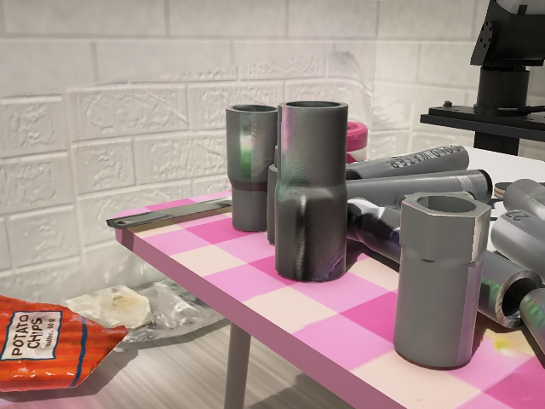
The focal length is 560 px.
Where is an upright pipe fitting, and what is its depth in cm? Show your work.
Pixel: (422, 313)
Opposite edges: (436, 366), (447, 193)
Size in pixels = √((447 − 436)² + (366 − 193)²) = 173 px
Physical size ≈ 6.7 cm
Depth = focal length × physical size ÷ size in pixels = 560 × 6.7 ÷ 173 = 21.7 cm
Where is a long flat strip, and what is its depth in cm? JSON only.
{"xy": [220, 204], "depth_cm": 40.7}
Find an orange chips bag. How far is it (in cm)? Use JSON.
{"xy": [45, 342], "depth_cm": 67.5}
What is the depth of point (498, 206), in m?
0.42
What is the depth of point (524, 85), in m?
0.74
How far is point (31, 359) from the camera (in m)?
0.65
